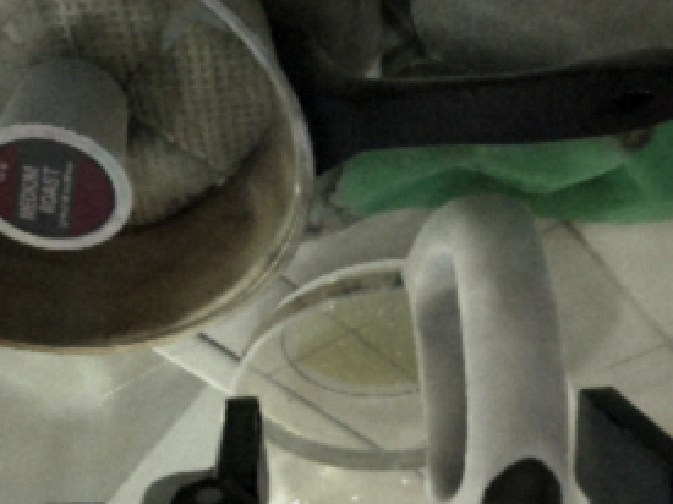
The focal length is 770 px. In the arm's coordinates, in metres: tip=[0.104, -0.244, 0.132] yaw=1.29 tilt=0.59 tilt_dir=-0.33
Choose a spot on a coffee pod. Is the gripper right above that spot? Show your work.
Coffee pod: at (77, 106)
Going straight down, the gripper lands at: (369, 108)
Gap right in the image ≈ -0.089 m
Gap up in the image ≈ 0.010 m
Image right, in the arm's axes = (cos(yaw), sin(yaw)) = (cos(1.29), sin(1.29)) = (0.277, 0.961)
Image up, in the arm's axes = (-sin(yaw), cos(yaw)) = (-0.961, 0.277)
Move = gap right × image right + gap up × image up = -0.089 × (0.277, 0.961) + 0.010 × (-0.961, 0.277) = (-0.034, -0.083) m
Goal = tip + move = (0.104, -0.244) + (-0.034, -0.083) = (0.070, -0.327) m
Length of the move = √((-0.034)² + (-0.083)²) = 0.090 m
Lined up (within 0.02 m)? 0.090 ≥ 0.02, so no
